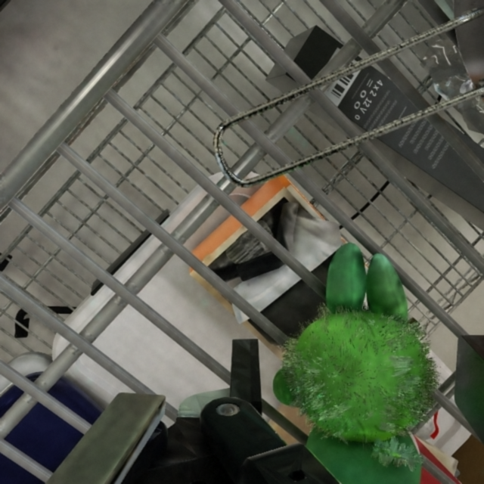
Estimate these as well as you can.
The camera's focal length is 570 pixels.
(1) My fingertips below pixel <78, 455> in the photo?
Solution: no
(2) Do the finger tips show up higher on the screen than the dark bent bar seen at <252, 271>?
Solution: no
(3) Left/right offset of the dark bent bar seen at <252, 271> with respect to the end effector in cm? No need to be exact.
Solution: left by 3 centimeters
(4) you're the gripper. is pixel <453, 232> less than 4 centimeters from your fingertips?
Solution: no
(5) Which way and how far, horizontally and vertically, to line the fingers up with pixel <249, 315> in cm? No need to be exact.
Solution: left by 3 centimeters, up by 1 centimeter
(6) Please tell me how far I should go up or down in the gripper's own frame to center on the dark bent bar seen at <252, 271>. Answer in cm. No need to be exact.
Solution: down by 8 centimeters
